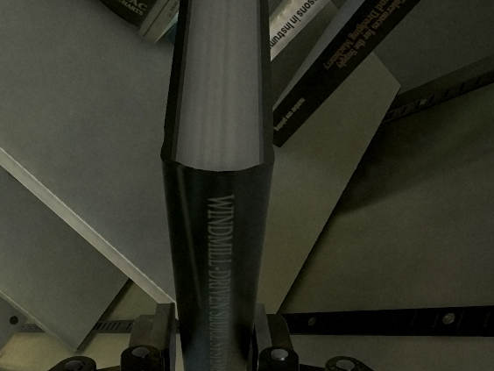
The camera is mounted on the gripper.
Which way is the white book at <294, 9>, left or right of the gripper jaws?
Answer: Right
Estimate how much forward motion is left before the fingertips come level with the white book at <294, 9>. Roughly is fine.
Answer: 13 centimeters
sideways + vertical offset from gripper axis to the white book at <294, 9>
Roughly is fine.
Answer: Right: 5 centimeters, up: 12 centimeters
